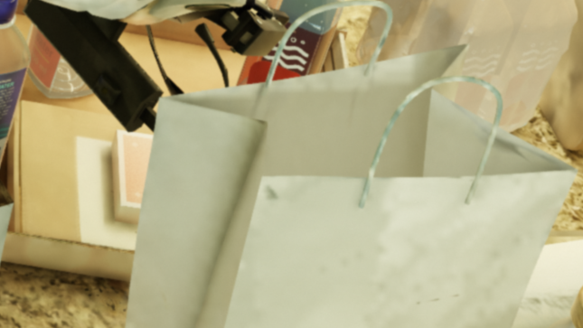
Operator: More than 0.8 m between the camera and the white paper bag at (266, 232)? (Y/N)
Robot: Y
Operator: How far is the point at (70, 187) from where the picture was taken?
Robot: From the viewpoint of this photo, the point at (70, 187) is 2.37 m away.
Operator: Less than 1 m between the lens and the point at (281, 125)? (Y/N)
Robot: N
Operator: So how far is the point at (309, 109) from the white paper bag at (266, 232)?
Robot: Taking depth into account, the point at (309, 109) and the white paper bag at (266, 232) are 0.12 m apart.
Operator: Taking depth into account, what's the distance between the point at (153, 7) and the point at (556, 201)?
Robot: Going straight from the point at (153, 7) to the point at (556, 201) covers 0.33 m.
